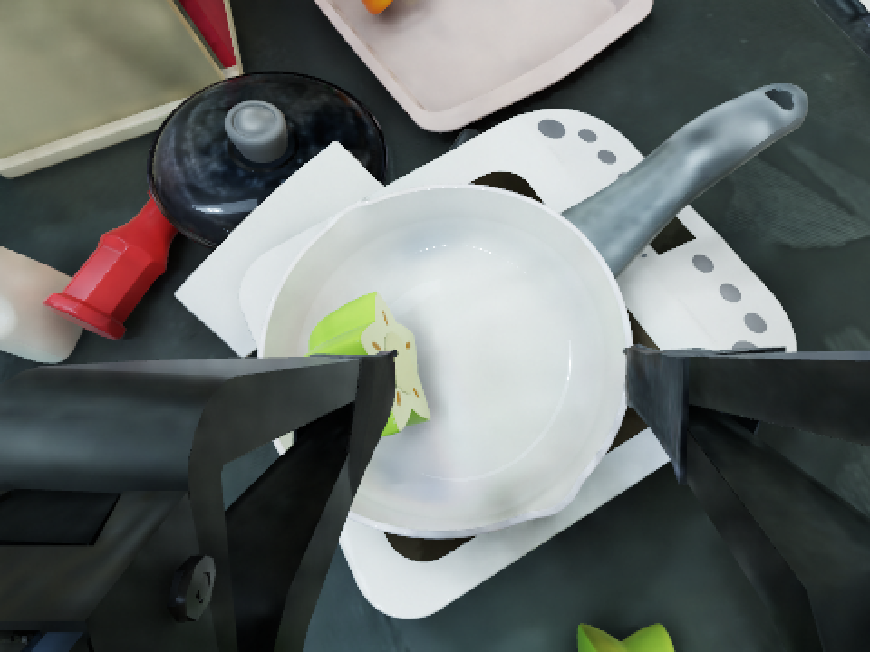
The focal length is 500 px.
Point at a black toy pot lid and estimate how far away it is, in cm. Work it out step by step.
Position in the image: (189, 156)
Edge pixels: (150, 190), (367, 108)
Span in the image = √((367 − 150)² + (190 − 108)²) = 232 px
Real span ≈ 11.4 cm
Depth = focal length × real span ÷ span in the image = 500 × 11.4 ÷ 232 = 24.6 cm
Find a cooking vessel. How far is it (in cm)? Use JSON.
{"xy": [435, 256], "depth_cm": 19.3}
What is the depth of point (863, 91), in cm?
24.4
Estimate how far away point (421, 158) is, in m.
0.259
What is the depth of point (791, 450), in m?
0.190
